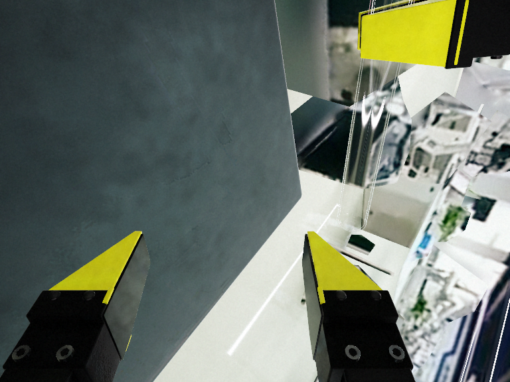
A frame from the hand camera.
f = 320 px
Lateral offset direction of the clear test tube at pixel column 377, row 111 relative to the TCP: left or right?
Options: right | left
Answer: right
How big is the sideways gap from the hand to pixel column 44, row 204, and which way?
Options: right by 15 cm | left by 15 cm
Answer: left by 15 cm
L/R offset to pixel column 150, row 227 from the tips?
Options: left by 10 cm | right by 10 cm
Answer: left by 10 cm
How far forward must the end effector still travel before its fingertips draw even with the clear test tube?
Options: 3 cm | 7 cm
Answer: 7 cm
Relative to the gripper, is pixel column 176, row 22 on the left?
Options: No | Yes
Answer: Yes
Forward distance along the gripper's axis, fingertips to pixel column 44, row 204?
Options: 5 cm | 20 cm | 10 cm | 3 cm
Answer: 10 cm
